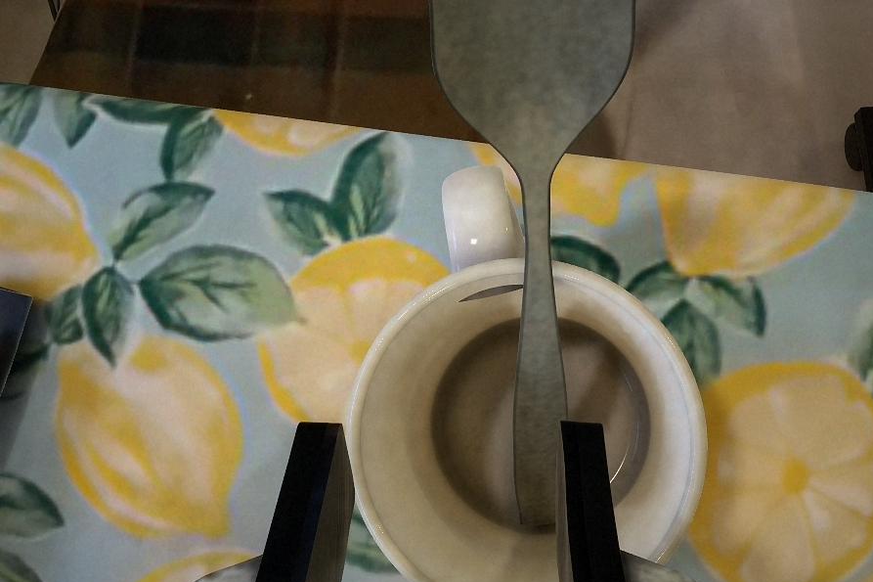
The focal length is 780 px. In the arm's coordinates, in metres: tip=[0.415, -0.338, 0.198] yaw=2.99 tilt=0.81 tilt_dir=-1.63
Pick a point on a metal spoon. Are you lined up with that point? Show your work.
Metal spoon: at (553, 72)
Going straight down, the gripper lands at: (514, 425)
Error right in the image ≈ 0.018 m
Error up in the image ≈ 0.076 m
Image right, in the arm's axes = (cos(yaw), sin(yaw)) = (cos(2.99), sin(2.99)) = (-0.989, 0.151)
Image up, in the arm's axes = (-sin(yaw), cos(yaw)) = (-0.151, -0.989)
Move = error right · image right + error up · image up = 0.018 · (-0.989, 0.151) + 0.076 · (-0.151, -0.989) = (-0.029, -0.072) m
New position = tip + move = (0.415, -0.338) + (-0.029, -0.072) = (0.386, -0.410) m
Length of the move = √((-0.029)² + (-0.072)²) = 0.078 m
Lined up (within 0.02 m)? 0.078 ≥ 0.02, so no
